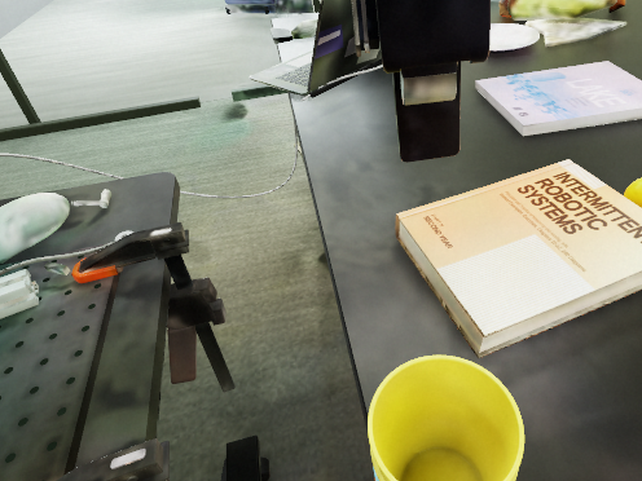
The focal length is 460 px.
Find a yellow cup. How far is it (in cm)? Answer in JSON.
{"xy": [426, 413], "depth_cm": 28.5}
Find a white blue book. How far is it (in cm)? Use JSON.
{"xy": [566, 105], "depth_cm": 77.8}
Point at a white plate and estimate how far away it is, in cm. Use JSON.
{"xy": [502, 32], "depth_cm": 115.6}
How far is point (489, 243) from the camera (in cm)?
48.2
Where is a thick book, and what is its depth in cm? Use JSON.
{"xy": [511, 257], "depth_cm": 46.3}
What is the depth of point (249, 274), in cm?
156.2
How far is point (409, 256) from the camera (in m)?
0.53
